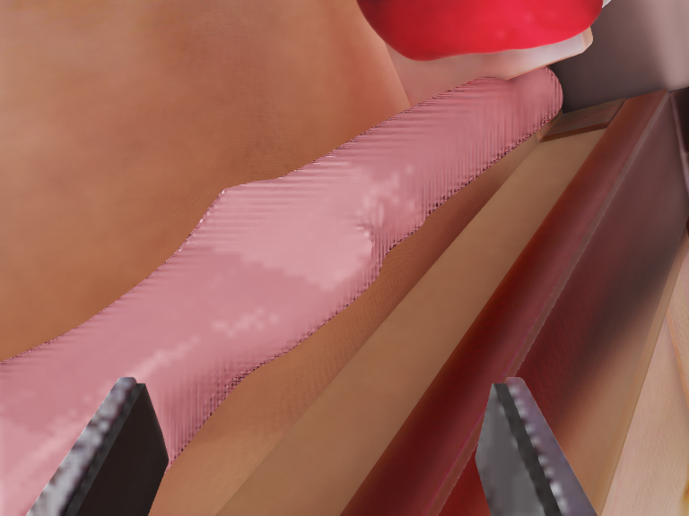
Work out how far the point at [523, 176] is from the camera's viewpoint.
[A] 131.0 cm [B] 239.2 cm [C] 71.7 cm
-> C
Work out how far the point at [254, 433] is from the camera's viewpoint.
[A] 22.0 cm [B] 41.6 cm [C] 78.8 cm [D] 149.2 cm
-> B
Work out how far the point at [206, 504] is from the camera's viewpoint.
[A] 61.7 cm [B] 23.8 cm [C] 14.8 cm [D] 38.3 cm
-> D
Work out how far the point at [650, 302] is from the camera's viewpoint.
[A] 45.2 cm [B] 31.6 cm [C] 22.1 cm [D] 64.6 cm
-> D
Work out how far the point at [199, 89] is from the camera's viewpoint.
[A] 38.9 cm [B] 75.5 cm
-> A
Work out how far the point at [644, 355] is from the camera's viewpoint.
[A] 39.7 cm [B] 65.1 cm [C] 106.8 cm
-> B
